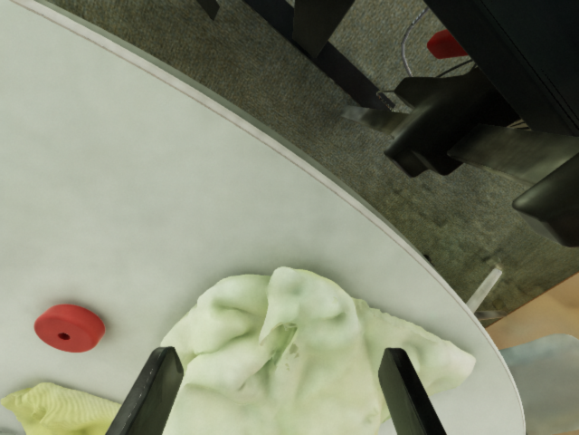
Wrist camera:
If you measured straight from the spot at x=494, y=357 to the spot at x=560, y=353 with a ruler, what would you get in centimeters? Round it. Use a full sentence.
Answer: In the real scene, the spot at x=494, y=357 and the spot at x=560, y=353 are separated by 74 centimeters, point to point.
Estimate how far from the lens the spot at x=411, y=410 is. (Unit: centimeters) Round it. Use a full sentence.
Answer: The photo places the spot at x=411, y=410 at a depth of 7 centimeters.
Can you tell how far the spot at x=494, y=357 is from the camera in centimeters? Round it. Use a full sentence.
Answer: The camera's distance to the spot at x=494, y=357 comes out to 17 centimeters.
